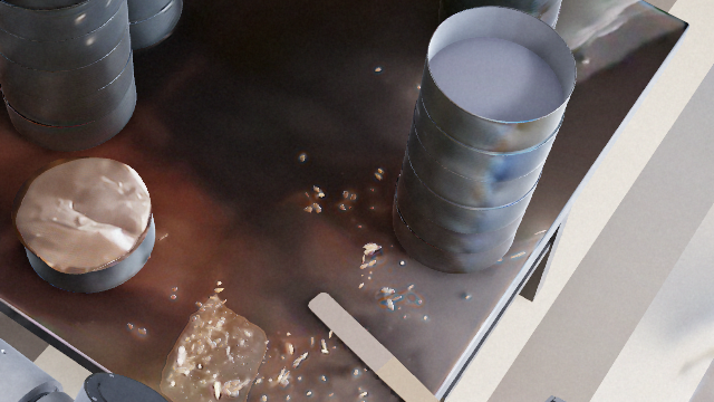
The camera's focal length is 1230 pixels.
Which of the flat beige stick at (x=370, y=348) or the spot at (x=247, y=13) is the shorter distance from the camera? the flat beige stick at (x=370, y=348)
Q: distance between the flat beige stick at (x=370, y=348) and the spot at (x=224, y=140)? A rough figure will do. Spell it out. thirty-four centimetres
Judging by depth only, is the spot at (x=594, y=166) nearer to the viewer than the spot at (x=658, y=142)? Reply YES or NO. YES
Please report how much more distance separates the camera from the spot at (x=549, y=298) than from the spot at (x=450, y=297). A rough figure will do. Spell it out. eighty-six centimetres
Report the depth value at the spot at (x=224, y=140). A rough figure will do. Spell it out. one hundred fifty-four centimetres
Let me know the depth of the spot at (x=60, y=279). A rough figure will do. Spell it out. one hundred forty centimetres
